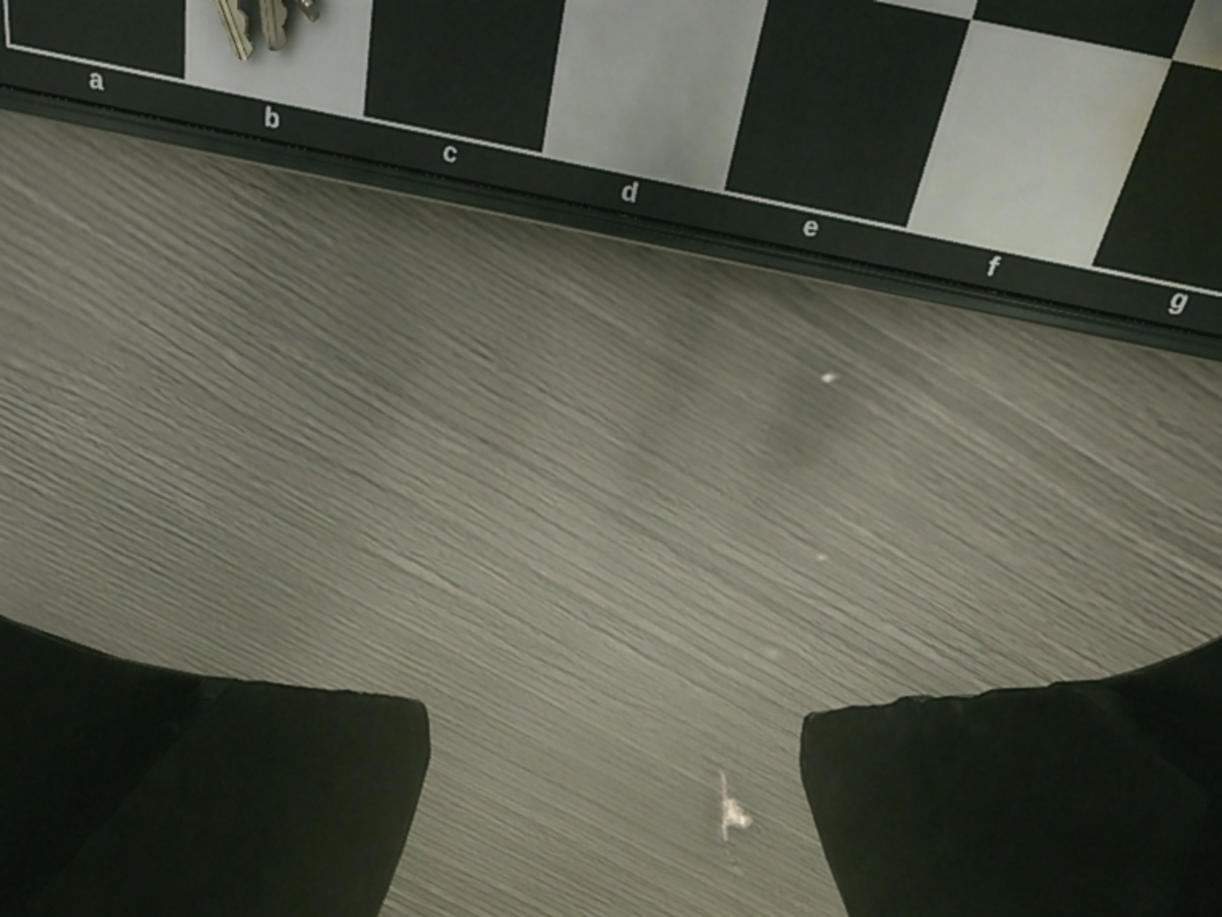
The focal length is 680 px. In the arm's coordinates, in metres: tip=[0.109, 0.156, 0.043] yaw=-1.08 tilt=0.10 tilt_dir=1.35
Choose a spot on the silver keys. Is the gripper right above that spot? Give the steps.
Silver keys: at (244, 51)
Where the gripper would land: (635, 515)
Gap right in the image ≈ -0.073 m
Gap up in the image ≈ 0.100 m
Image right, in the arm's axes = (cos(yaw), sin(yaw)) = (cos(-1.08), sin(-1.08)) = (0.471, -0.882)
Image up, in the arm's axes = (-sin(yaw), cos(yaw)) = (0.882, 0.471)
Move = gap right × image right + gap up × image up = -0.073 × (0.471, -0.882) + 0.100 × (0.882, 0.471) = (0.054, 0.111) m
Goal = tip + move = (0.109, 0.156) + (0.054, 0.111) = (0.163, 0.267) m
Distance to move = √(0.054² + 0.111²) = 0.123 m
Lined up (within 0.02 m)? 0.123 ≥ 0.02, so no
